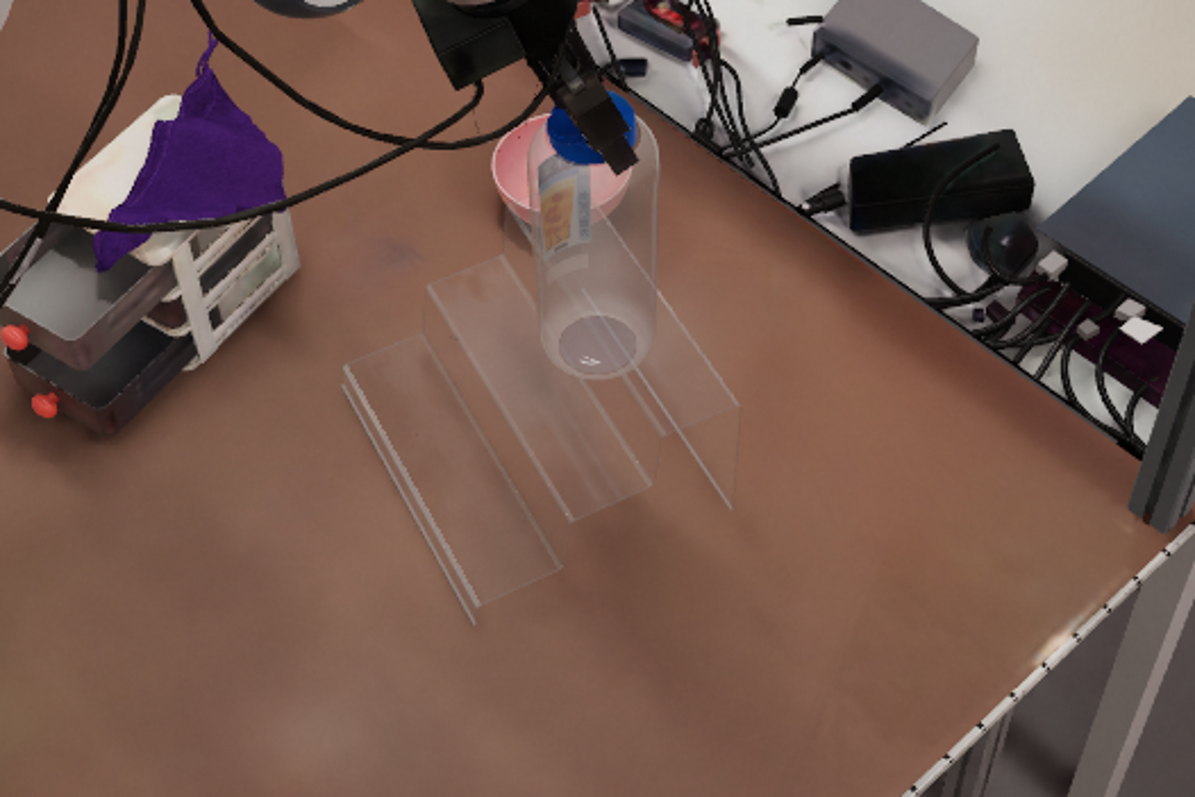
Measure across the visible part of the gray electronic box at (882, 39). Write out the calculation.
True size ≈ 15.6 cm
Edges: (831, 7), (956, 86)
Size in the image = √((956 − 831)² + (86 − 7)²) = 148 px
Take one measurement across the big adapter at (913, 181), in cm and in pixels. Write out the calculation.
True size ≈ 17.7 cm
Edges: (847, 190), (1028, 168)
Size in the image = √((1028 − 847)² + (190 − 168)²) = 182 px
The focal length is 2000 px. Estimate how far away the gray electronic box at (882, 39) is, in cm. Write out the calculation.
Depth = focal length × true size / size in the image = 2000 × 15.6 / 148 = 210.8 cm
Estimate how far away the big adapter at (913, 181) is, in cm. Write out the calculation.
Depth = focal length × true size / size in the image = 2000 × 17.7 / 182 = 194.5 cm
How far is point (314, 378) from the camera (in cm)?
181.4
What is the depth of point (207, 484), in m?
1.742
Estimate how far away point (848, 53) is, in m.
2.028
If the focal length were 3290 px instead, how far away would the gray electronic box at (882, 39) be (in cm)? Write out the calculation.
Depth = focal length × true size / size in the image = 3290 × 15.6 / 148 = 346.8 cm
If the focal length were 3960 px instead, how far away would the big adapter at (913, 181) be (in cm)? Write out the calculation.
Depth = focal length × true size / size in the image = 3960 × 17.7 / 182 = 385.1 cm
